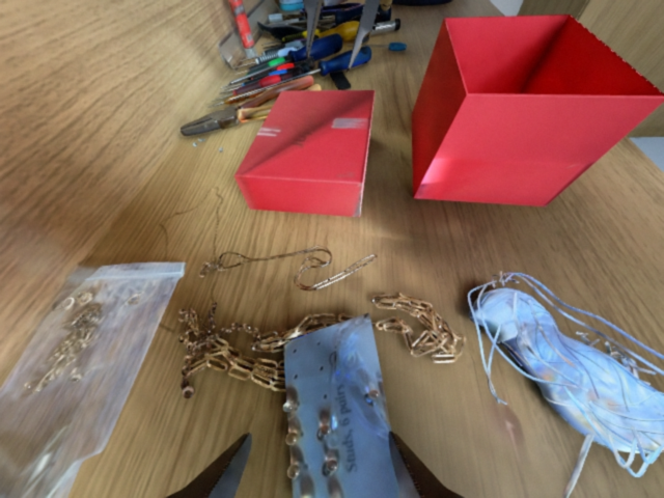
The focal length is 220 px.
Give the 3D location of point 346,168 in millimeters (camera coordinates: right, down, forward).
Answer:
(10, -57, 159)

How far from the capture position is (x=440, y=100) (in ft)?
0.52

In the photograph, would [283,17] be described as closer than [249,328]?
No

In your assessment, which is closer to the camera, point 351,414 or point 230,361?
point 351,414

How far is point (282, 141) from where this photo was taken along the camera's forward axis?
0.600 ft

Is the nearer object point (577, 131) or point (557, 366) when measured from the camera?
point (557, 366)

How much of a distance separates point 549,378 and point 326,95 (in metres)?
0.26

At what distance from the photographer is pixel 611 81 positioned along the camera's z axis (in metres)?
0.13

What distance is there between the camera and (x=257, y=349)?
0.422 feet

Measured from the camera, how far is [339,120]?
19.2cm

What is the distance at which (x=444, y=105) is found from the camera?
14.8cm

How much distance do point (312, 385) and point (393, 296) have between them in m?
0.07

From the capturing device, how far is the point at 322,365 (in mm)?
114

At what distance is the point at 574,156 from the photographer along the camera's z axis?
13.6 cm

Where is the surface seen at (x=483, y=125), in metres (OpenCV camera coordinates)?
(0.088, -0.072, 0.130)

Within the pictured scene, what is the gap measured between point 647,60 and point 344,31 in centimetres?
157.1

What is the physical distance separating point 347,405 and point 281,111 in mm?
232
